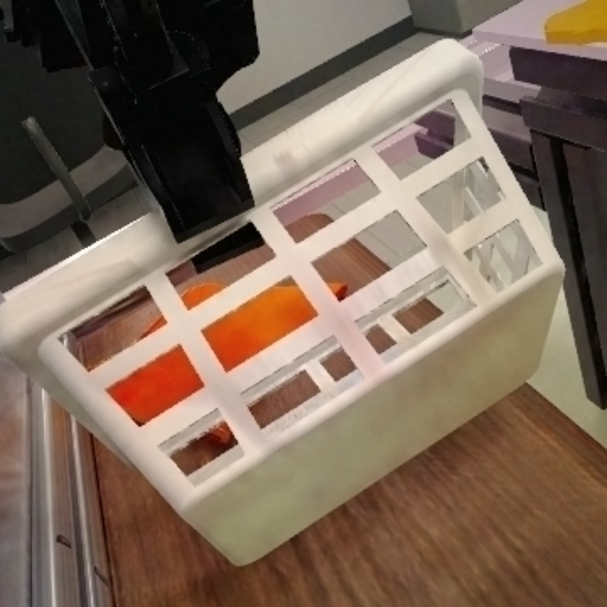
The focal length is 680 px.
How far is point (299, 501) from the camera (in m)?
0.180
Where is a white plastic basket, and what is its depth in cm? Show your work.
Location: (257, 499)
Endpoints: (106, 445), (522, 191)
Apparent span = sqrt((522 - 106)**2 + (445 - 191)**2) = 487 px
True span ~ 11.8 cm
Depth = focal length * true span / apparent span = 680 * 11.8 / 487 = 16.5 cm
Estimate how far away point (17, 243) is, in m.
2.002
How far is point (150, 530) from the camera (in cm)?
26.8
